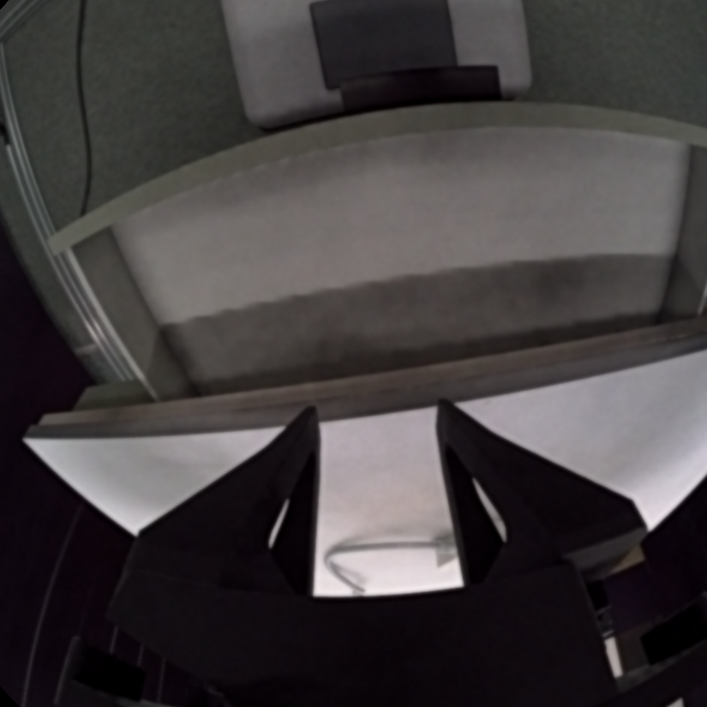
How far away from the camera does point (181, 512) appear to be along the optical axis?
5.3 cm

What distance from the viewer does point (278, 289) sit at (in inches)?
8.98

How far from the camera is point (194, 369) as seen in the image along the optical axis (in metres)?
0.275

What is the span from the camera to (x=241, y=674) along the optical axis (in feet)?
0.097

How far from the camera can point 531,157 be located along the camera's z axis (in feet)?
0.543

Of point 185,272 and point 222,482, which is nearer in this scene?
point 222,482

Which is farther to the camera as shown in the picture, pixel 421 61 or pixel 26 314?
pixel 26 314

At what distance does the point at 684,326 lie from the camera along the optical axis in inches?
6.63

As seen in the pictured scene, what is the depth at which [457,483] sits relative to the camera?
9.7 cm

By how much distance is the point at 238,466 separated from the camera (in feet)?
0.234

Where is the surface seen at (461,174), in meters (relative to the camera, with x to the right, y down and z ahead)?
(0.062, -0.104, 0.177)

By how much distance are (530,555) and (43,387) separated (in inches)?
50.34

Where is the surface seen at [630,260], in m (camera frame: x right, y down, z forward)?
(0.214, -0.072, 0.202)

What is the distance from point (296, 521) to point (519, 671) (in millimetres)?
79

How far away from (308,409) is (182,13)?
2.818 ft

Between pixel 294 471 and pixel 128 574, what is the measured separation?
48 millimetres

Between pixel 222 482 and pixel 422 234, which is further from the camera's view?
pixel 422 234
